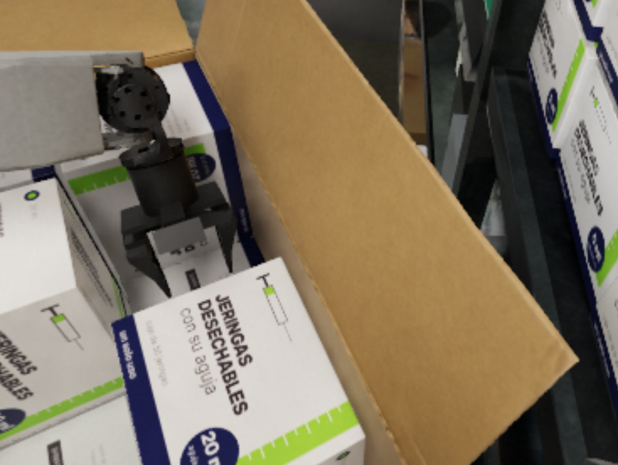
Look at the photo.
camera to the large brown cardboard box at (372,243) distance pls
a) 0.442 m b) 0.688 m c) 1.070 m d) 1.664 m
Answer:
a) 0.442 m
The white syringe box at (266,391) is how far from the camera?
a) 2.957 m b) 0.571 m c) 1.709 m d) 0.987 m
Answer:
b) 0.571 m
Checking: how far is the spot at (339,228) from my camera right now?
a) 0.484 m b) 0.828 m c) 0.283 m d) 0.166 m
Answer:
a) 0.484 m
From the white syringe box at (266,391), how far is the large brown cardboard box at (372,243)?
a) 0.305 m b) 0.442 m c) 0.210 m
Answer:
c) 0.210 m
